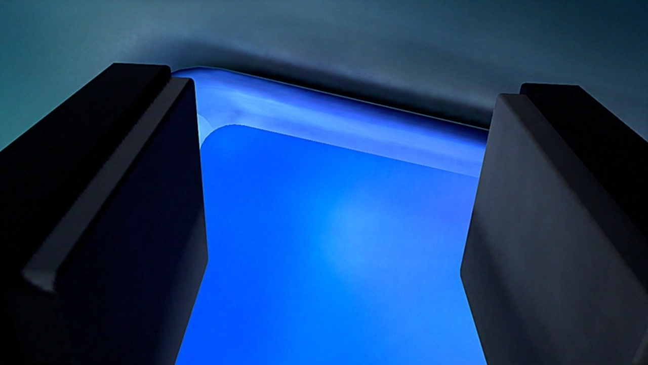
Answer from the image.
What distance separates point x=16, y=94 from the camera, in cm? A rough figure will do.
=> Around 19 cm
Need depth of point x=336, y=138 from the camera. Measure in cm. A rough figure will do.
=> Around 20 cm
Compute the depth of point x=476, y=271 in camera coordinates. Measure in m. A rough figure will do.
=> Around 0.07 m
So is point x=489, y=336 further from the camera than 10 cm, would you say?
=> Nope
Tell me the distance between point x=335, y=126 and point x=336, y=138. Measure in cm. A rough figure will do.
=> Around 1 cm
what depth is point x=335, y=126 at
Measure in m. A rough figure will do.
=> Around 0.19 m
